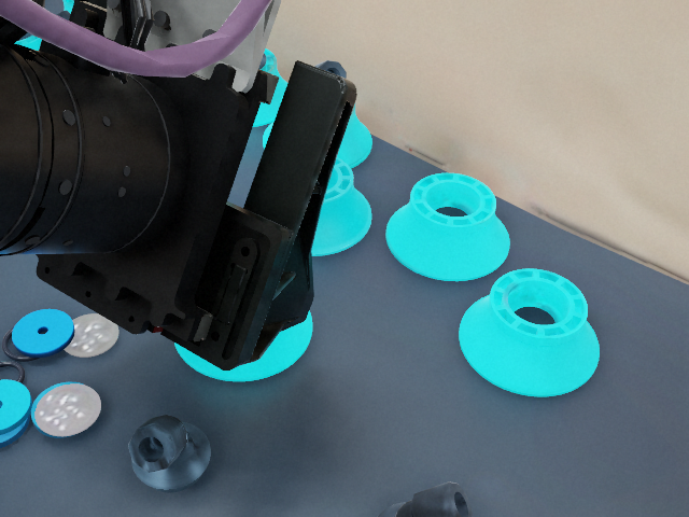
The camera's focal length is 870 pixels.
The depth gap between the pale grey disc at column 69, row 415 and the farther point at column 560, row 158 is 10.0 cm.
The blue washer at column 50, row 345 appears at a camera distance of 37.6 cm.
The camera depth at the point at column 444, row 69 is 47.1 cm.
